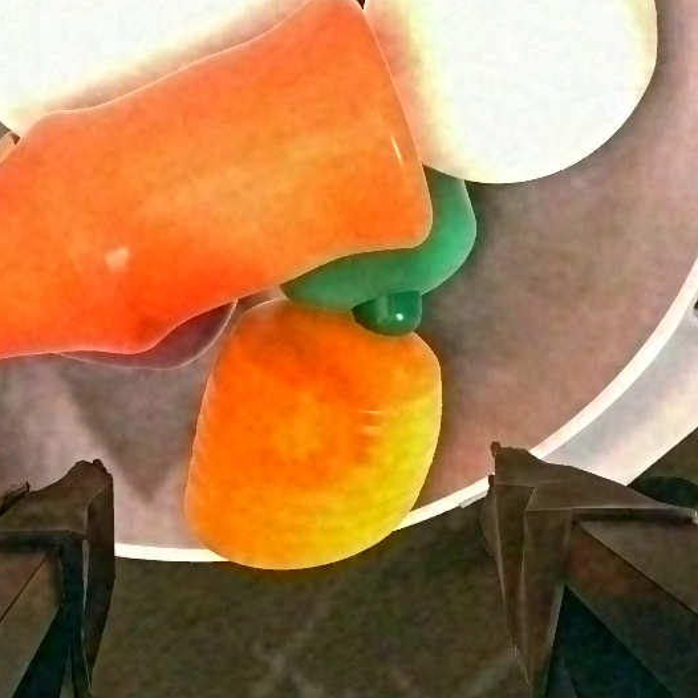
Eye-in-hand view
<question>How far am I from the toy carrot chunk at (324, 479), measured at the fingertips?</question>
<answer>0.7 inches</answer>
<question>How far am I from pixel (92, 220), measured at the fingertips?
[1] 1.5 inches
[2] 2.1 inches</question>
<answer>1</answer>
